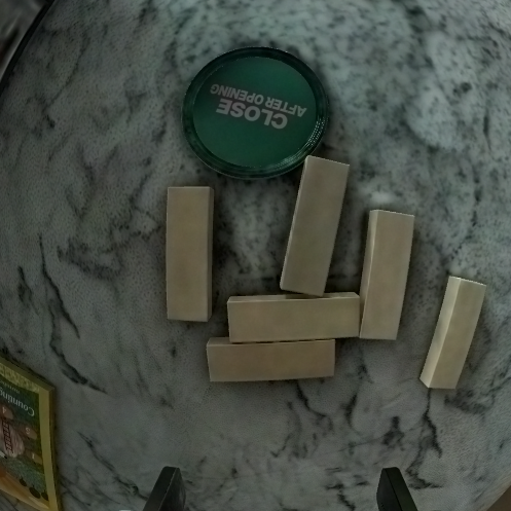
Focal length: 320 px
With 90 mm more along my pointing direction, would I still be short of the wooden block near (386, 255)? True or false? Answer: False.
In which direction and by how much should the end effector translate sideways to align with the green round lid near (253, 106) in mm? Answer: Just about 17 mm to the left.
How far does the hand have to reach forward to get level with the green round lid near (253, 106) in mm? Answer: Approximately 69 mm.
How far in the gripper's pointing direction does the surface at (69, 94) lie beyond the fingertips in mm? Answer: Close to 68 mm.
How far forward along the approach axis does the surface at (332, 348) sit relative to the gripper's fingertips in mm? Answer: 60 mm from the fingertips.
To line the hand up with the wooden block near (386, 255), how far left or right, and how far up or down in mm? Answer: 59 mm to the right and 90 mm up.
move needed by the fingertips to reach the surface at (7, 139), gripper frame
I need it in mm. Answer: Head 211 mm to the left, 185 mm up and 65 mm forward.
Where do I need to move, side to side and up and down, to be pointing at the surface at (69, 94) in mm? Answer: Jog 149 mm to the left and 207 mm up.
